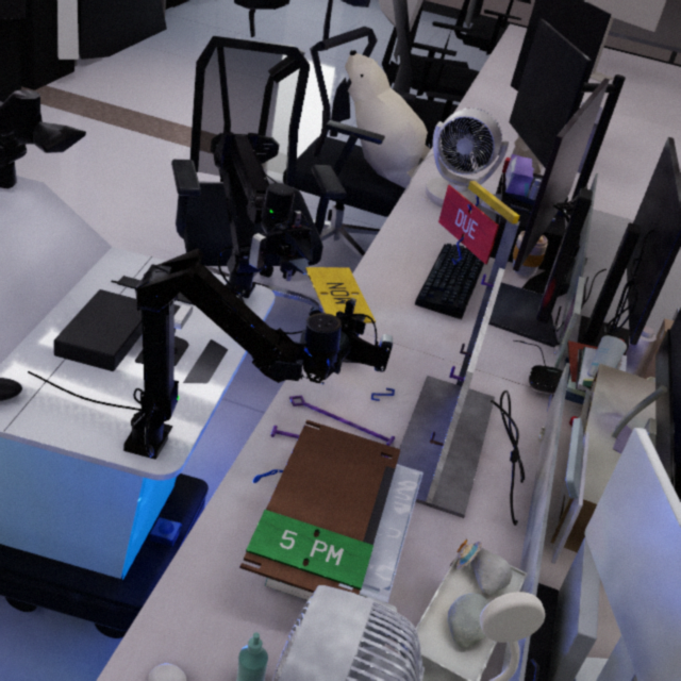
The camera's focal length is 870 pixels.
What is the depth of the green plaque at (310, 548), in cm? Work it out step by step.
Actual size ≈ 19.0 cm
Edge pixels: (255, 530), (366, 567)
Size in the image = √((366 - 255)² + (567 - 530)²) = 117 px
Distance = focal length · actual size / size in the image = 870 · 19.0 / 117 = 141.3 cm
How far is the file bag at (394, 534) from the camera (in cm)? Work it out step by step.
Actual size ≈ 4.9 cm
Edge pixels: (377, 529), (405, 537)
Size in the image = √((405 - 377)² + (537 - 529)²) = 29 px
Distance = focal length · actual size / size in the image = 870 · 4.9 / 29 = 147.0 cm
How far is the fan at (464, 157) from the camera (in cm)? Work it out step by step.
Actual size ≈ 22.0 cm
Edge pixels: (434, 153), (501, 163)
Size in the image = √((501 - 434)² + (163 - 153)²) = 68 px
Distance = focal length · actual size / size in the image = 870 · 22.0 / 68 = 281.5 cm
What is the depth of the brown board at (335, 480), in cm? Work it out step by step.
Actual size ≈ 19.0 cm
Edge pixels: (286, 464), (387, 497)
Size in the image = √((387 - 286)² + (497 - 464)²) = 106 px
Distance = focal length · actual size / size in the image = 870 · 19.0 / 106 = 155.9 cm
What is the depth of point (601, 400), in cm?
186.9
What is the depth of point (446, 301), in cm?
228.9
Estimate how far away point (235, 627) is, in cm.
140.6
